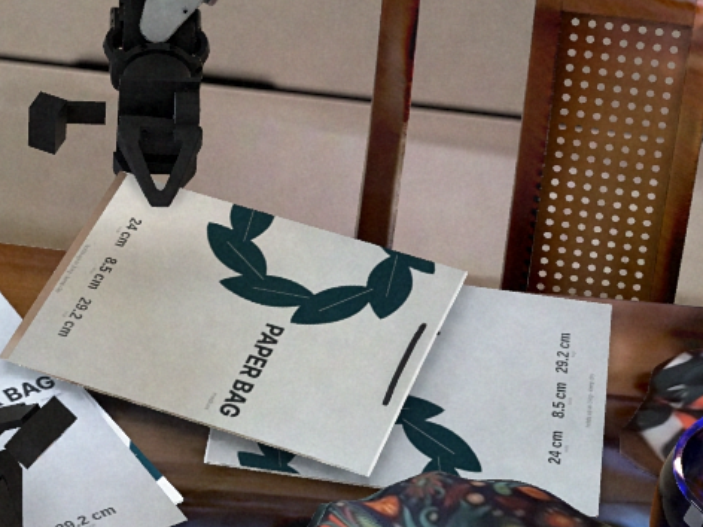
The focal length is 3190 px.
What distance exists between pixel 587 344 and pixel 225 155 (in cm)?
118.8

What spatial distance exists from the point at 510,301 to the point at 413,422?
168 millimetres

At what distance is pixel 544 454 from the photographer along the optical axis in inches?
93.69

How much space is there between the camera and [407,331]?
7.975ft

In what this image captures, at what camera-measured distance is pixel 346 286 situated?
246.3cm

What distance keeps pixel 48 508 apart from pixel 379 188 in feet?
1.437

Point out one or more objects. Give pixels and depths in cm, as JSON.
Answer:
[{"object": "flat white paper bag", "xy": [334, 356], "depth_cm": 240.2}]

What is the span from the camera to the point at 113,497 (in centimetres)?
229.7

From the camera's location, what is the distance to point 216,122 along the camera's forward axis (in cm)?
358.1

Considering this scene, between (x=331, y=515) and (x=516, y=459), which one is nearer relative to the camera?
(x=331, y=515)

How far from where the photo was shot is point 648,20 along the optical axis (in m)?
2.467

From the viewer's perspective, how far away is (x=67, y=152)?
3.624 metres

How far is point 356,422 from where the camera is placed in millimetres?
2351

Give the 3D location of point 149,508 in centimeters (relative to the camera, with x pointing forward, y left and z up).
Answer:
(229.2, 14.5, -17.7)

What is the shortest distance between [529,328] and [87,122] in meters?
0.404

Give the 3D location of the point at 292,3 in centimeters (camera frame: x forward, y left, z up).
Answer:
(347.1, 6.4, 28.2)
